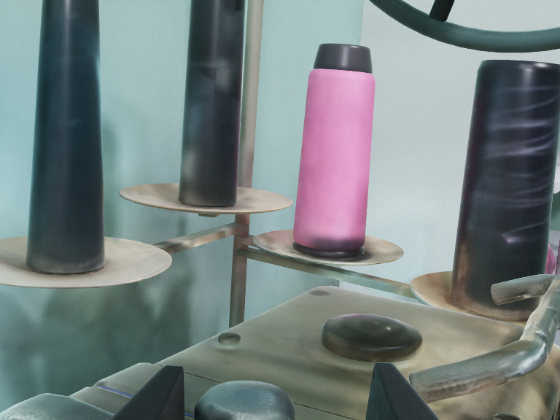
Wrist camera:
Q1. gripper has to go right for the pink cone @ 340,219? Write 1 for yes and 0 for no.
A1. 1

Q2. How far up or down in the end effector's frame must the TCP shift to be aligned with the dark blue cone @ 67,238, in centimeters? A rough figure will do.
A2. 12cm down

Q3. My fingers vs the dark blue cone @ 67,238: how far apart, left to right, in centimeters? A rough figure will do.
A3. 14cm left

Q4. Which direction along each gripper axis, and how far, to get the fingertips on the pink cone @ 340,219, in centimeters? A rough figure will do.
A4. 2cm right, 18cm down, 38cm forward

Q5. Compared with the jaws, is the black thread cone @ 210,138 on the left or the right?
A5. Left

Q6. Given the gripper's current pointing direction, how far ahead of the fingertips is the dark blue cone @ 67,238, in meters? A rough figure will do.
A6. Approximately 0.25m

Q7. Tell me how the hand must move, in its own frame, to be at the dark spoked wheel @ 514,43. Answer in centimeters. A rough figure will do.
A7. 5cm right, 4cm up, 6cm forward

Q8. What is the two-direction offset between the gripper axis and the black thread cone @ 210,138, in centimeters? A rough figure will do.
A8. 7cm left, 11cm down

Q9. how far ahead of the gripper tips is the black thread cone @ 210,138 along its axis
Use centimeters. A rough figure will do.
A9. Approximately 36cm

